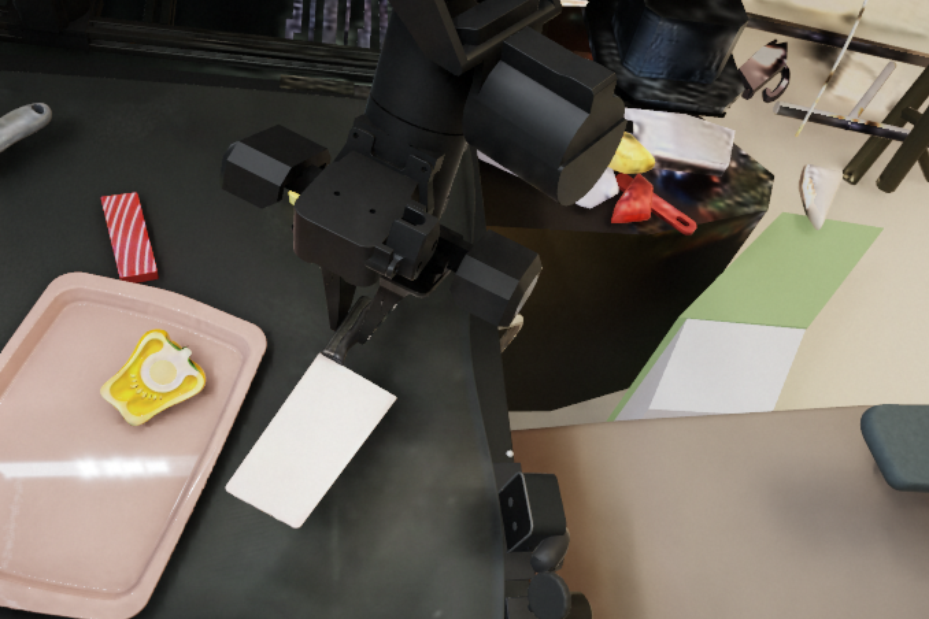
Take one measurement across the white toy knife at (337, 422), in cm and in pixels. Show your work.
True size ≈ 5.3 cm
Edge pixels: (293, 390), (364, 441)
Size in the image = sqrt((364 - 293)^2 + (441 - 390)^2) = 87 px
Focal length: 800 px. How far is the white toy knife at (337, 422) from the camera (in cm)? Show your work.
Distance = focal length * true size / size in the image = 800 * 5.3 / 87 = 48.7 cm
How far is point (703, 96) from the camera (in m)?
0.786
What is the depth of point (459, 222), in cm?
67.3
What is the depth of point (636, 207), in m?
1.045
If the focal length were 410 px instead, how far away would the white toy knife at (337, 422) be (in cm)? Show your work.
Distance = focal length * true size / size in the image = 410 * 5.3 / 87 = 25.0 cm
